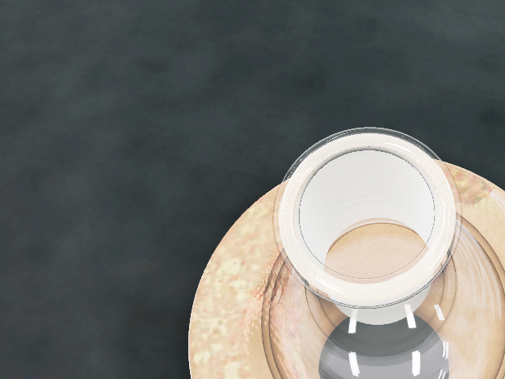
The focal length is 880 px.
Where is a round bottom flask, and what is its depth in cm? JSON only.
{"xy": [397, 321], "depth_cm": 13.2}
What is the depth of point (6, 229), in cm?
21.9
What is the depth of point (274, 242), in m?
0.184
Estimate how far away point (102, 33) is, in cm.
25.6
